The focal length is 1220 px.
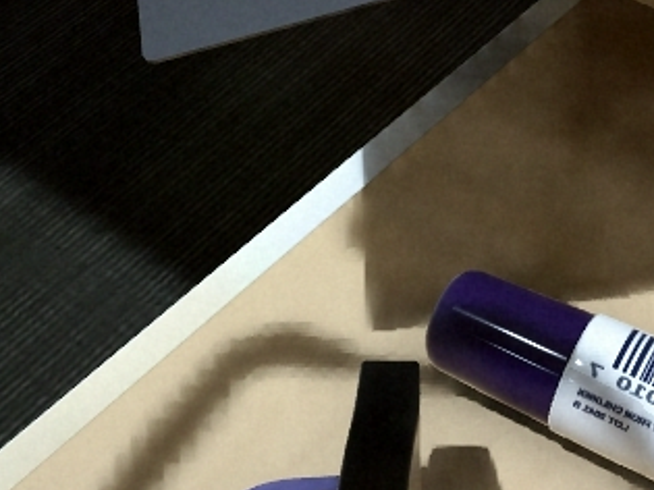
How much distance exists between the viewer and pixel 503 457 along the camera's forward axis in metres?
0.174

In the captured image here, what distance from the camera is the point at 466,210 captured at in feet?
0.672

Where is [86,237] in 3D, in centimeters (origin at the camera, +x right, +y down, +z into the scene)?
(-21.7, -0.7, 113.4)

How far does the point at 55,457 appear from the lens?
7.17 inches

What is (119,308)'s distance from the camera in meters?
1.078

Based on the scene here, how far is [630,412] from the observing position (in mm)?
159

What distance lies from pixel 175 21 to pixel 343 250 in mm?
71

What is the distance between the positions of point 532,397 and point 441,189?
5.3cm

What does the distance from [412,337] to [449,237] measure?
0.069 feet

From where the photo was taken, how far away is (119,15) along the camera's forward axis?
1.332 metres

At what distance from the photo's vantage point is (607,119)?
0.215 meters

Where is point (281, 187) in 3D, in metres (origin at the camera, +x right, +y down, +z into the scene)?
(-0.042, -0.053, 1.149)

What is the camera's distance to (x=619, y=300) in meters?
0.190

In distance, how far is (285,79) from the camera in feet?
4.079

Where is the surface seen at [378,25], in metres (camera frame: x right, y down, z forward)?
(0.055, -0.230, 1.283)
